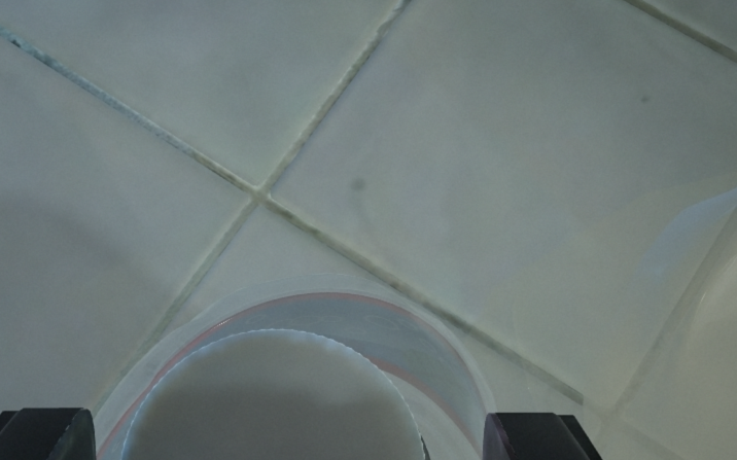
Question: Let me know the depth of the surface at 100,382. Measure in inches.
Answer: Approximately 12.1 inches.

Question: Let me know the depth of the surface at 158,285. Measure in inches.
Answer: Approximately 12.5 inches.

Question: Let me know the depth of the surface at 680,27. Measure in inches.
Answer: Approximately 13.8 inches.

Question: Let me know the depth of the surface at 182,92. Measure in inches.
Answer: Approximately 13.3 inches.

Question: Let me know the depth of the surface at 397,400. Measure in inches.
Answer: Approximately 4.2 inches.

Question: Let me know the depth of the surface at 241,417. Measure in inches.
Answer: Approximately 4.1 inches.

